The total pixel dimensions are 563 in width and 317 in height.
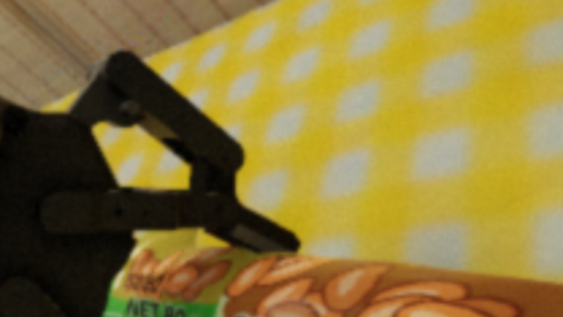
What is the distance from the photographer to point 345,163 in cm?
33.1

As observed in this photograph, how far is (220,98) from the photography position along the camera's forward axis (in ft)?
1.507

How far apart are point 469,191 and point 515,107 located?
4.8cm

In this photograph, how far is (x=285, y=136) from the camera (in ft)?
1.244

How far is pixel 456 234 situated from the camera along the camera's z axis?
0.868 feet

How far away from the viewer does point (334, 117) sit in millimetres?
362

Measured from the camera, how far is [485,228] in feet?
0.847

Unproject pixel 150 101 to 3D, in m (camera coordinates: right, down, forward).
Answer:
(-0.043, -0.019, 0.187)

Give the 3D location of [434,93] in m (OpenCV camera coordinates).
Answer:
(0.080, -0.035, 0.325)

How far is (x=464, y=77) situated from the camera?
1.047ft

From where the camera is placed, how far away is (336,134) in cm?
35.1

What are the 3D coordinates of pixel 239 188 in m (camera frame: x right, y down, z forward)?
(-0.028, 0.019, 0.374)

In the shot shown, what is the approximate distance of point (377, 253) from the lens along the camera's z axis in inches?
11.09
